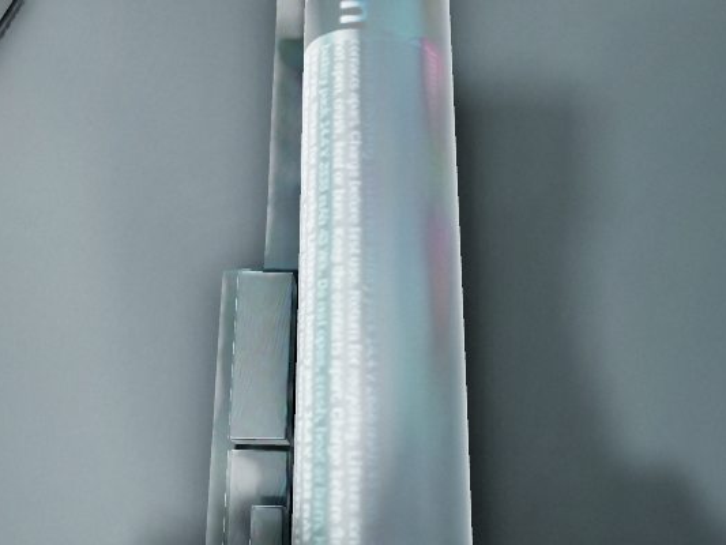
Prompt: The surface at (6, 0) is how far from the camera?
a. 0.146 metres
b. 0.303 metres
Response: a. 0.146 metres

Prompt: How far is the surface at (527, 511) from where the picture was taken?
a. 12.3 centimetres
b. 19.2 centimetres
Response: a. 12.3 centimetres

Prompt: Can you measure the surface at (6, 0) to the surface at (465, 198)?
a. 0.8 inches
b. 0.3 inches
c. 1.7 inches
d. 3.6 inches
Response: d. 3.6 inches

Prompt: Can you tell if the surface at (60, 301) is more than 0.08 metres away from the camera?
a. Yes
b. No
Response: a. Yes

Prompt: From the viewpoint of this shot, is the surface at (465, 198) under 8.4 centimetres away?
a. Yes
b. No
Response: b. No

